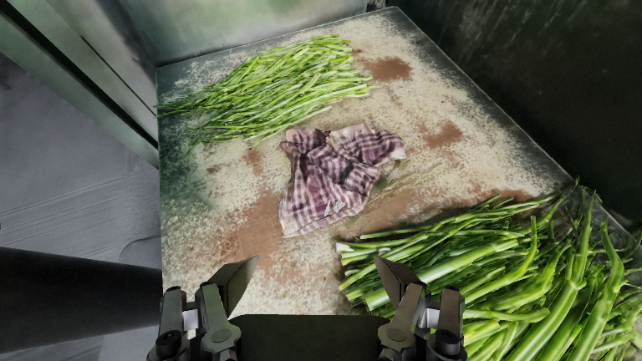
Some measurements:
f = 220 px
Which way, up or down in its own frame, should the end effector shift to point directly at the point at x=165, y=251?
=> down
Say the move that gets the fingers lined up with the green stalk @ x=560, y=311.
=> 10.1 in to the right; 3.2 in down
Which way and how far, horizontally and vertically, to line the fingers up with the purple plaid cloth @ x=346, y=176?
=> 1.8 in to the right; 2.3 in up
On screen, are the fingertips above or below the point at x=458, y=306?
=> above
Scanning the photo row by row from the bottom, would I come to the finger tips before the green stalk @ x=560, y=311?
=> no
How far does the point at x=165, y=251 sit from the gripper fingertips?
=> 11.2 in
